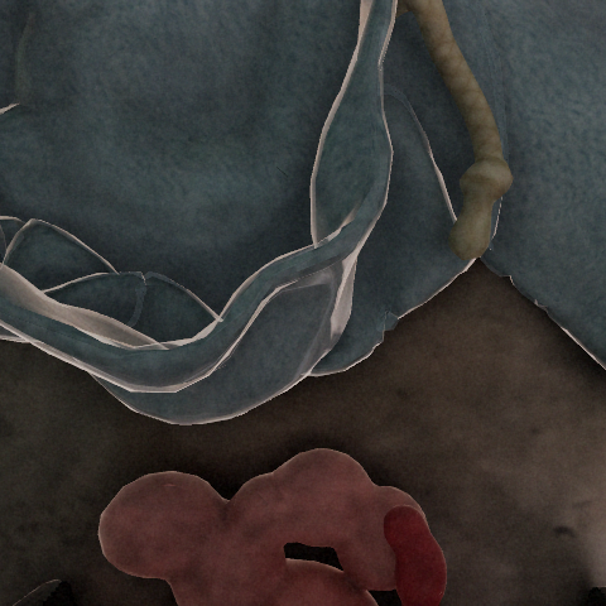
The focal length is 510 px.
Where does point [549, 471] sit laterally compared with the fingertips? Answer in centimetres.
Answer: 4 centimetres to the right.
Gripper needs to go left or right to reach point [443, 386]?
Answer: Right.
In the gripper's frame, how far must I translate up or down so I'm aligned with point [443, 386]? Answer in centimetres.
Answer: 3 centimetres up.
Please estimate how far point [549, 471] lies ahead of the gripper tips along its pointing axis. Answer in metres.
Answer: 0.01 metres.
